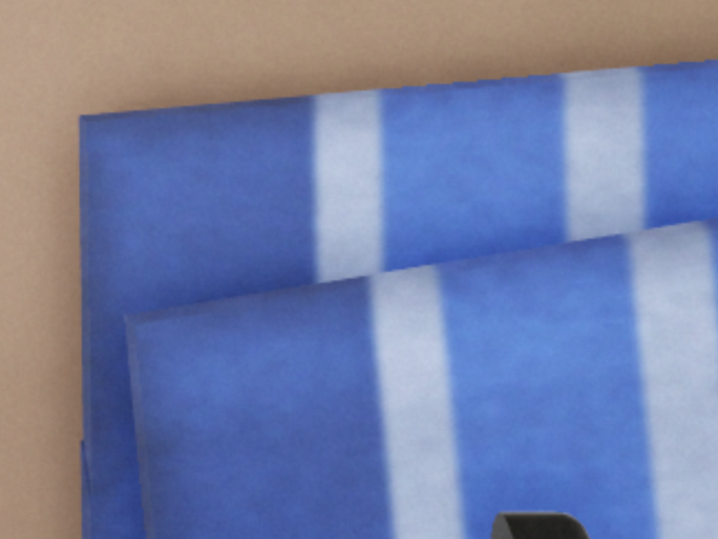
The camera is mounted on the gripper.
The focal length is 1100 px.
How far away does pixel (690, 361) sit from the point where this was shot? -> 4.2 in.
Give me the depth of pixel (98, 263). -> 4.3 in.
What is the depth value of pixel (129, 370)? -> 4.2 in.
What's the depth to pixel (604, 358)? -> 4.2 in.
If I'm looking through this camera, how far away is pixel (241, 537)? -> 4.1 in.
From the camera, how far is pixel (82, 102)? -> 4.5 in.
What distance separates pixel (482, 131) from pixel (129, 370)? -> 1.7 in.
